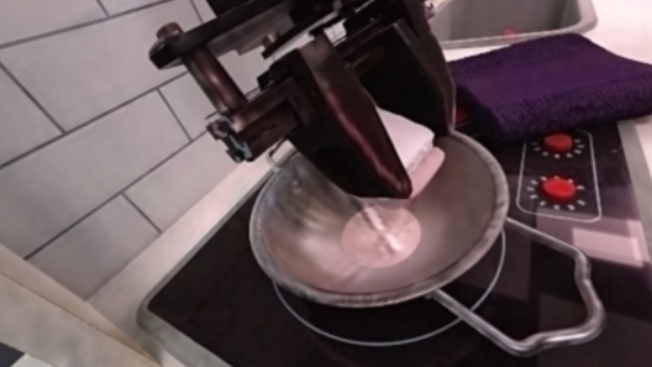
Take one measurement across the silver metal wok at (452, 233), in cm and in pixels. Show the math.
Real size ≈ 11.6 cm
Endpoints: (265, 184), (590, 270)
Apparent size = √((590 − 265)² + (270 − 184)²) = 336 px
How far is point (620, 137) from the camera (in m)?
0.146
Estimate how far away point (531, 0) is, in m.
0.429
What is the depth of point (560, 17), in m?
0.414
